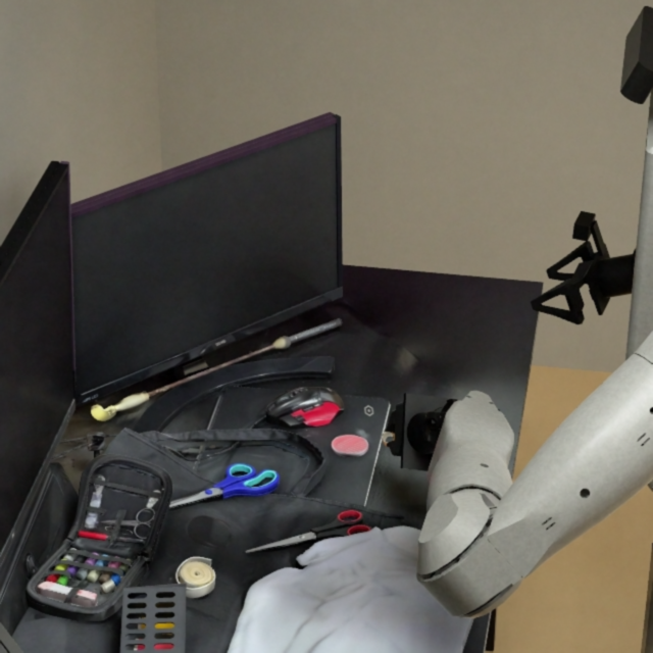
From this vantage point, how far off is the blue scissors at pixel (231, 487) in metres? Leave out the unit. 2.98
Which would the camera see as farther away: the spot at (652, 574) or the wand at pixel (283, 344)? wand at pixel (283, 344)
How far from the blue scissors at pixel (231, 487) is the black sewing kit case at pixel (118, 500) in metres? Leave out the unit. 0.19
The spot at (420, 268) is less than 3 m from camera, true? no
